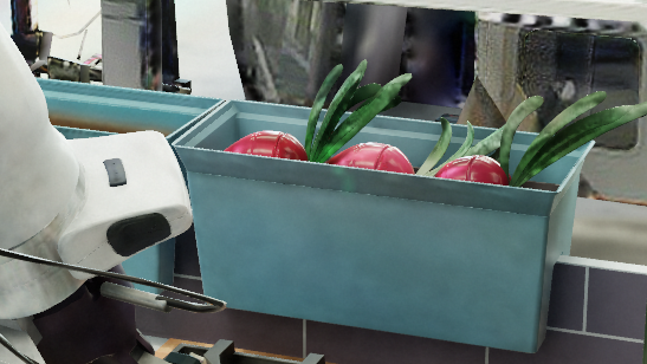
### So how far away from us is the toy radish at (286, 145) in this picture?
127 centimetres.

### 250 centimetres: is the surface at (115, 122) farther than that from the camera? Yes or no?
no

### For my depth test, please say which of the surface at (441, 194) and the surface at (88, 307) is the farther object.
Farther: the surface at (441, 194)

### Looking at this photo, what's the depth of the surface at (479, 246)?
Roughly 122 centimetres.

### Tell me if the surface at (492, 214) is beyond 170 centimetres from the camera. Yes or no?
no

